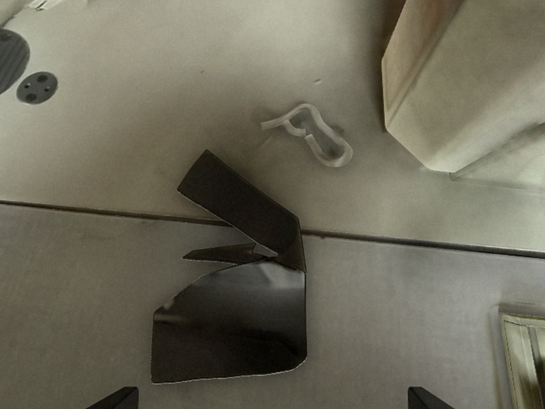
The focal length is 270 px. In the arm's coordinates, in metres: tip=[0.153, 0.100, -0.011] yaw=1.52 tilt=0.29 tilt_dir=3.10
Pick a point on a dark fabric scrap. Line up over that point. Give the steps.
Dark fabric scrap: at (201, 338)
Where the gripper would land: (279, 365)
Offset right in the picture ≈ -0.037 m
Offset up in the picture ≈ 0.010 m
Picture right, in the arm's axes = (cos(yaw), sin(yaw)) = (cos(1.52), sin(1.52)) = (0.051, 0.999)
Picture up, in the arm's axes = (-sin(yaw), cos(yaw)) = (-0.999, 0.051)
Move = offset right × picture right + offset up × picture up = -0.037 × (0.051, 0.999) + 0.010 × (-0.999, 0.051) = (-0.012, -0.036) m
Goal = tip + move = (0.153, 0.100) + (-0.012, -0.036) = (0.141, 0.064) m
Length of the move = √((-0.012)² + (-0.036)²) = 0.038 m
Lined up already (within 0.02 m)? 0.038 ≥ 0.02, so no
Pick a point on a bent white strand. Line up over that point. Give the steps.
Bent white strand: at (316, 118)
Where the gripper would land: (279, 365)
Offset right in the picture ≈ 0.022 m
Offset up in the picture ≈ 0.127 m
Picture right, in the arm's axes = (cos(yaw), sin(yaw)) = (cos(1.52), sin(1.52)) = (0.051, 0.999)
Picture up, in the arm's axes = (-sin(yaw), cos(yaw)) = (-0.999, 0.051)
Move = offset right × picture right + offset up × picture up = 0.022 × (0.051, 0.999) + 0.127 × (-0.999, 0.051) = (-0.126, 0.028) m
Goal = tip + move = (0.153, 0.100) + (-0.126, 0.028) = (0.027, 0.128) m
Length of the move = √((-0.126)² + 0.028²) = 0.129 m
Lined up already (within 0.02 m)? 0.129 ≥ 0.02, so no
